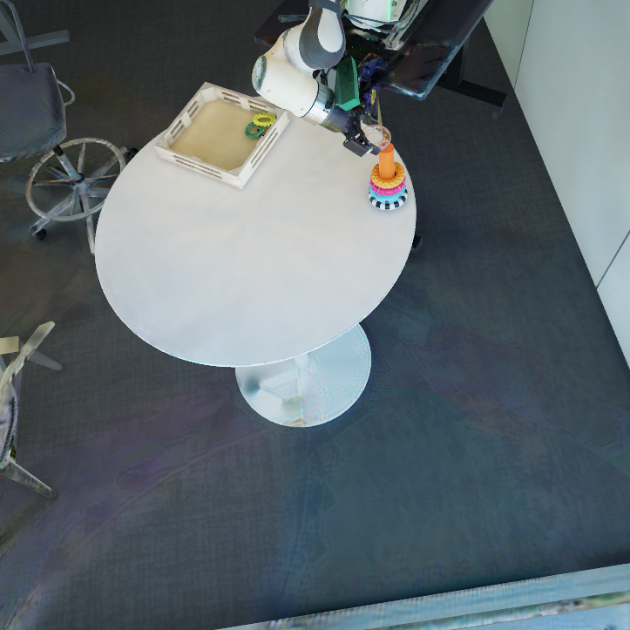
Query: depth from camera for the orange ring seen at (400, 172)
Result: 1.59 metres
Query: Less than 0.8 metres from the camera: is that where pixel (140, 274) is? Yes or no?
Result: no
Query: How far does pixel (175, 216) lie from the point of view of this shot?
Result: 1.75 metres
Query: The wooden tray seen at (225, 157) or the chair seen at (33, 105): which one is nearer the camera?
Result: the wooden tray
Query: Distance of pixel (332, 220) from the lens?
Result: 1.67 metres
